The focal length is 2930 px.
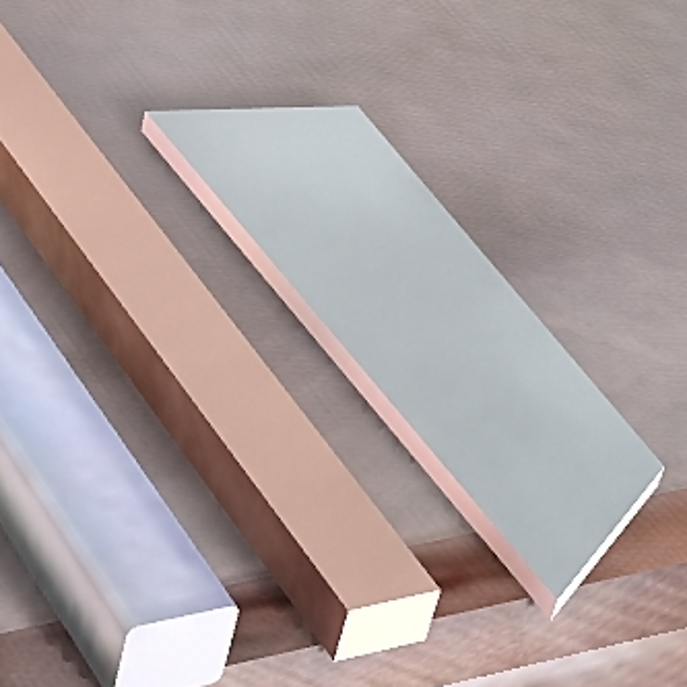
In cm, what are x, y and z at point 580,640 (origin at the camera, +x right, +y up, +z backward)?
(4.4, -5.6, -55.2)

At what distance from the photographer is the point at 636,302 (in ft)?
2.035

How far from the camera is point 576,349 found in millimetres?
602

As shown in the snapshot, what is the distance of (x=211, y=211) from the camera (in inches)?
24.09

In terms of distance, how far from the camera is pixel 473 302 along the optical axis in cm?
59.8

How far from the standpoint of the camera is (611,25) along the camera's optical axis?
714mm

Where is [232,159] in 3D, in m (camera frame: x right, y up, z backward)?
(-0.024, 0.039, -0.621)

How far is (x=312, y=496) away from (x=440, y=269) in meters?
0.093

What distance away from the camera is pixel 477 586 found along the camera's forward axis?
53.5 centimetres

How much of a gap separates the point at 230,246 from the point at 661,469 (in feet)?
0.337

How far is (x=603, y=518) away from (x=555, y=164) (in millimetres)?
130

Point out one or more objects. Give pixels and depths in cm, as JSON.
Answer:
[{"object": "pale flat panel", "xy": [384, 316], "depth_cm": 58.7}, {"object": "short lath", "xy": [62, 219], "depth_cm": 57.8}]

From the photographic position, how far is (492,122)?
66.6 cm

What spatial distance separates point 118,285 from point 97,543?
84 millimetres

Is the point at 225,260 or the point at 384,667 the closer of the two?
the point at 384,667

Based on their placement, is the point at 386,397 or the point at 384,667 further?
the point at 386,397

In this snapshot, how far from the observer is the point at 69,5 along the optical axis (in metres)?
0.668
